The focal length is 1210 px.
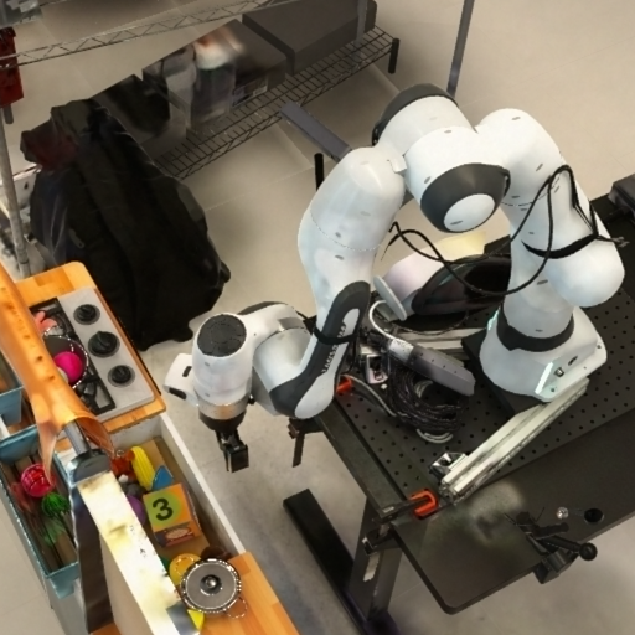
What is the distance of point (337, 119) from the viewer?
3.559 meters

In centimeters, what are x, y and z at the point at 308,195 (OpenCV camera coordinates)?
(-2.6, -34.0, 336.3)

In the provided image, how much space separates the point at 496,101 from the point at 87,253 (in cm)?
145.0

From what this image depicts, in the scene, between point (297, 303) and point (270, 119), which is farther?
point (270, 119)

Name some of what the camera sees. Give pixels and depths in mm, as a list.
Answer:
- toy cube (176, 521): 2098 mm
- orange towel (26, 349): 1658 mm
- shiny red ball (40, 484): 1917 mm

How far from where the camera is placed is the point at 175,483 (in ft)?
7.281

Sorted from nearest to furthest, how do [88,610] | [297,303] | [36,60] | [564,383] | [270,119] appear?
[88,610] → [564,383] → [36,60] → [297,303] → [270,119]

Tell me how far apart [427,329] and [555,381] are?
0.886 feet

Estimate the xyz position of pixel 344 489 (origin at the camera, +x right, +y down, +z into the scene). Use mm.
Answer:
(62, 398, 2797)

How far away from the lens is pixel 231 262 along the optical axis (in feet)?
10.481

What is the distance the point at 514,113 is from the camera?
158.3cm

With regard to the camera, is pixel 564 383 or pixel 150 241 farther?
pixel 150 241

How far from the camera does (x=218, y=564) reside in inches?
78.76

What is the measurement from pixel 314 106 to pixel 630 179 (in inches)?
54.62

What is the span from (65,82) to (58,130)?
630mm

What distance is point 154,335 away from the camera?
9.663ft

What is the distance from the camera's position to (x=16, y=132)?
3435 mm

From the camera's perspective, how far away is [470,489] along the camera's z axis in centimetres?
195.1
